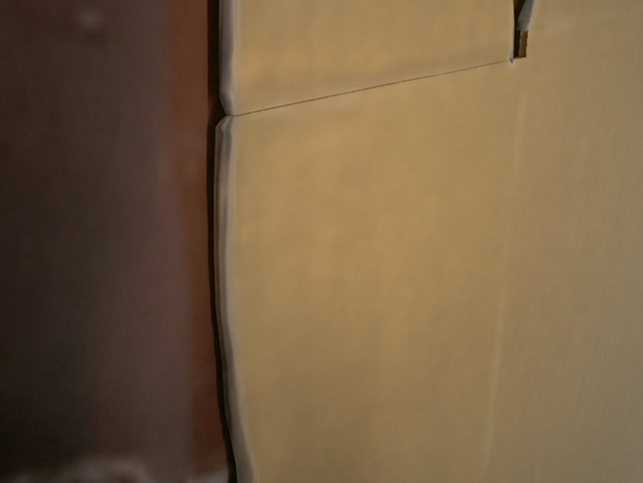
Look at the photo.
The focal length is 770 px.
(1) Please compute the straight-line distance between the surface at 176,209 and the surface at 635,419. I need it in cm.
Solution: Approximately 16.3 cm.
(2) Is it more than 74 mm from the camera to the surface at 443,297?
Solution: yes
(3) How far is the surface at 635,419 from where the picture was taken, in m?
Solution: The surface at 635,419 sits about 0.195 m away.
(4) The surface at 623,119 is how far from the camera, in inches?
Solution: About 5.2 in.
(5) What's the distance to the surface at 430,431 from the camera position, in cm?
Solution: Its depth is about 10.3 cm.
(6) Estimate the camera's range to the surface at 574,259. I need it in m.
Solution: The camera is 0.128 m from the surface at 574,259.
